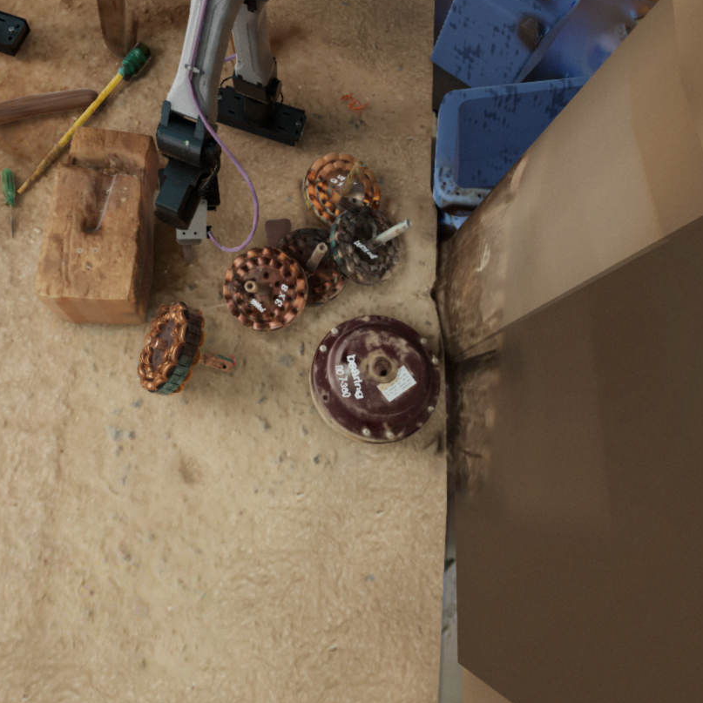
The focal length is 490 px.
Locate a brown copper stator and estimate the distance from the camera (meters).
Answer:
(260, 280), 0.932 meters

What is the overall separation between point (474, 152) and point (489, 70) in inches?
8.24

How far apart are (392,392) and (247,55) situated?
0.635 m

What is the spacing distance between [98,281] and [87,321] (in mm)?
127

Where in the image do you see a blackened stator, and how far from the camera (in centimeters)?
(374, 256), 100.5 centimeters

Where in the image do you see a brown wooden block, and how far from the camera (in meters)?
[101, 260], 0.824 meters

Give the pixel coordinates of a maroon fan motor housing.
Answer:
(388, 375)

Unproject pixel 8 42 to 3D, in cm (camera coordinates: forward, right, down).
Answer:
(98.8, -71.1, -64.1)

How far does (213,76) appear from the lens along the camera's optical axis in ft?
2.214

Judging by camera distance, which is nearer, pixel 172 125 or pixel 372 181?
pixel 172 125

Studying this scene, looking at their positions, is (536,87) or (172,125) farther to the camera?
(536,87)

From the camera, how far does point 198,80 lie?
0.664 meters

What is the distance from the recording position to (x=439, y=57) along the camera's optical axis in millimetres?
1222

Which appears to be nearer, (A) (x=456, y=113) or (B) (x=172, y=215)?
(B) (x=172, y=215)

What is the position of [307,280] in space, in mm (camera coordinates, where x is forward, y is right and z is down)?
(979, -89, -144)

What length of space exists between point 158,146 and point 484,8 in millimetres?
812

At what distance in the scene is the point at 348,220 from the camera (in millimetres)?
980

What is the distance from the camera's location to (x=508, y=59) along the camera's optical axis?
1141 mm

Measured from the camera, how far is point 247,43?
80.7 cm

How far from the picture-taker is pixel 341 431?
89.4 cm

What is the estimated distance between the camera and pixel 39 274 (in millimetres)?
797
